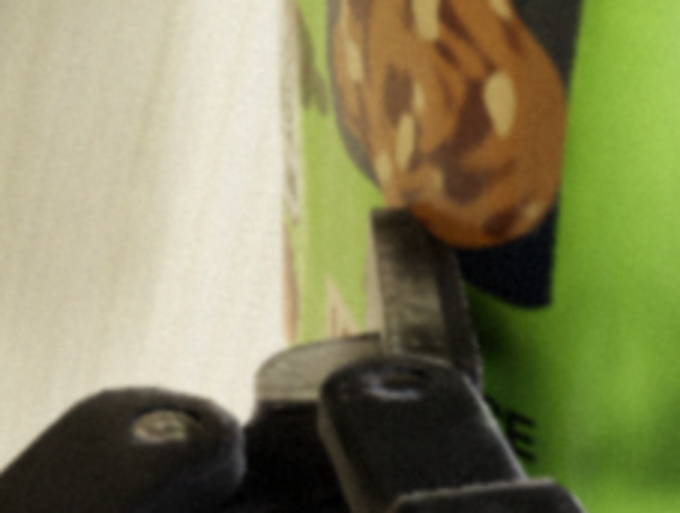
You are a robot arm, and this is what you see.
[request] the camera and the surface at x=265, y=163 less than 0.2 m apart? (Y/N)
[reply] N
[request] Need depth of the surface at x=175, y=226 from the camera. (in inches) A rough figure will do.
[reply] 13 in.
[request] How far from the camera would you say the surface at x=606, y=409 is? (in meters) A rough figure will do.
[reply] Looks like 0.15 m.
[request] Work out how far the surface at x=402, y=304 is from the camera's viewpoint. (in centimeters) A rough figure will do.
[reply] Roughly 14 cm from the viewpoint.
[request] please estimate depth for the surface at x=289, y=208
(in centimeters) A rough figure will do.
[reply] Estimated at 23 cm.
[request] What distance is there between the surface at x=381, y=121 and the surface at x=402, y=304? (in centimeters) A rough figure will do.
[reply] 3 cm or so.
